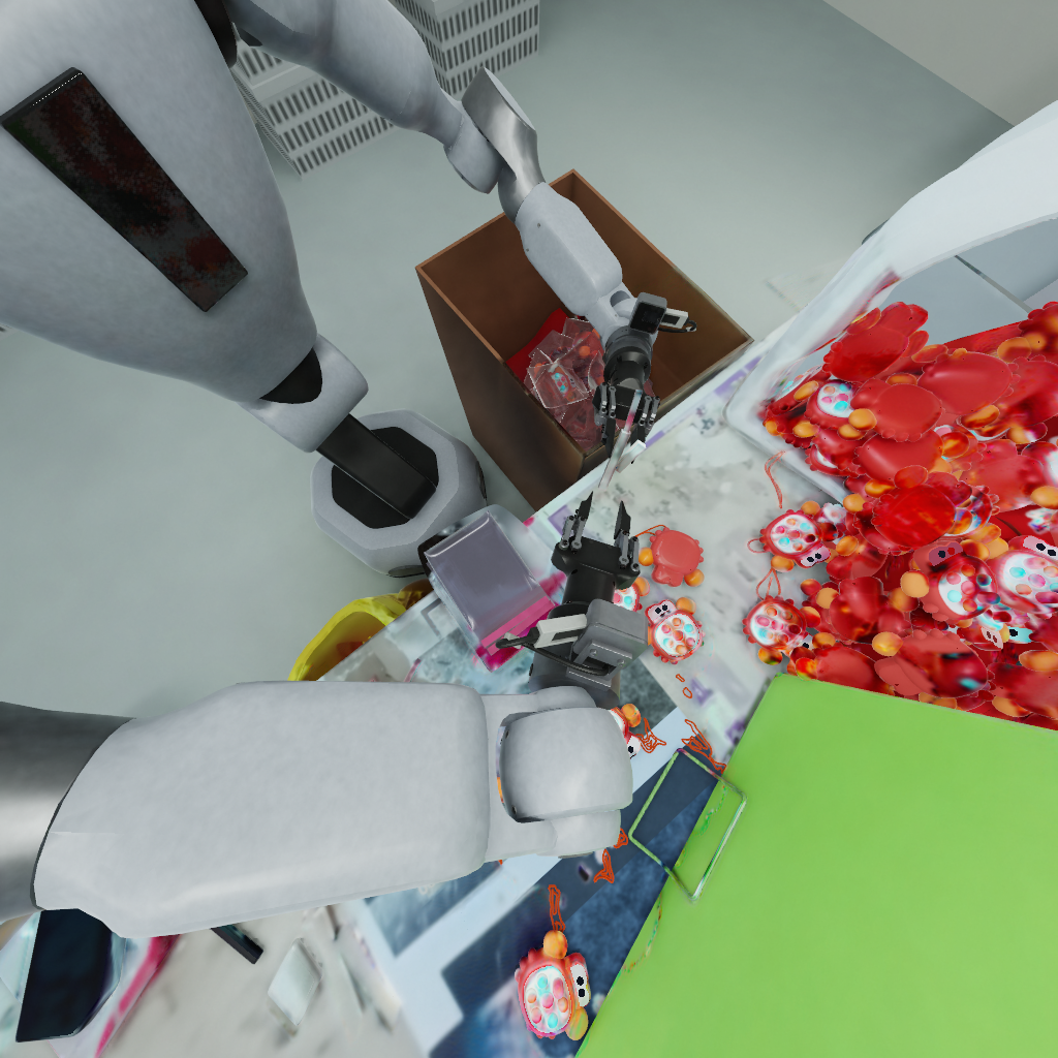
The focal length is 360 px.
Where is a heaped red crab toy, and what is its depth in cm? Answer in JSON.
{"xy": [958, 589], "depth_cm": 43.6}
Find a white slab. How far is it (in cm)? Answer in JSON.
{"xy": [289, 989], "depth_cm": 48.8}
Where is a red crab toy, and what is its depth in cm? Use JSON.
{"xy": [668, 622], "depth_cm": 58.4}
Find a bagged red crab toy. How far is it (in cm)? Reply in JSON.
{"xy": [576, 392], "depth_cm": 106.4}
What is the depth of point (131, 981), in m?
0.493
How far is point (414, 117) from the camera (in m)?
0.448
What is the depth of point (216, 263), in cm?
33.5
